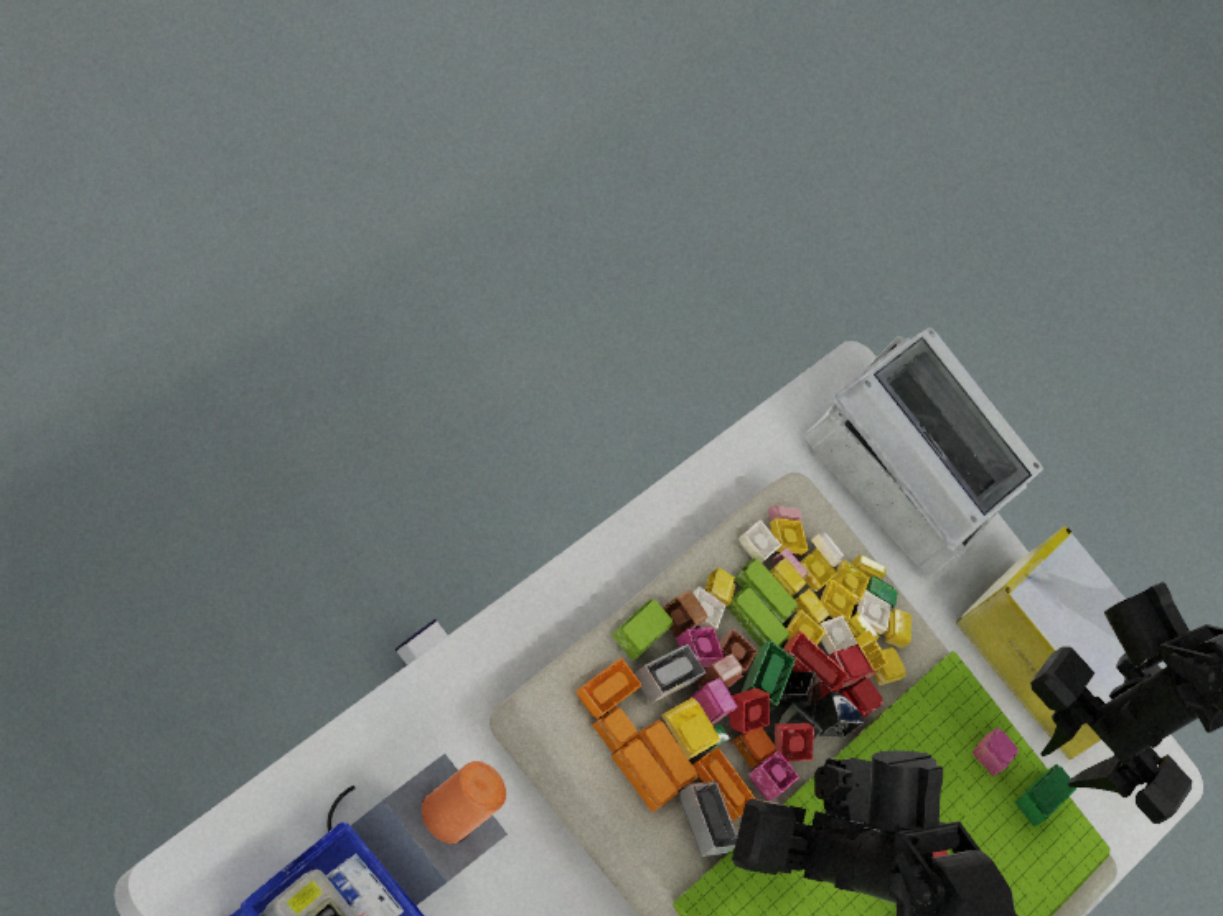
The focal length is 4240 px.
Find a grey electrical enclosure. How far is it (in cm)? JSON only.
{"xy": [889, 504], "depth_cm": 426.4}
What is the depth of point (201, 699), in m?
4.625
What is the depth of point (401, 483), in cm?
495.7
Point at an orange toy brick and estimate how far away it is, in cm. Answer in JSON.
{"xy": [676, 771], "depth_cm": 386.1}
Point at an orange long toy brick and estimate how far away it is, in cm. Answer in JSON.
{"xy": [658, 783], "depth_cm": 384.0}
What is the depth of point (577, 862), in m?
3.824
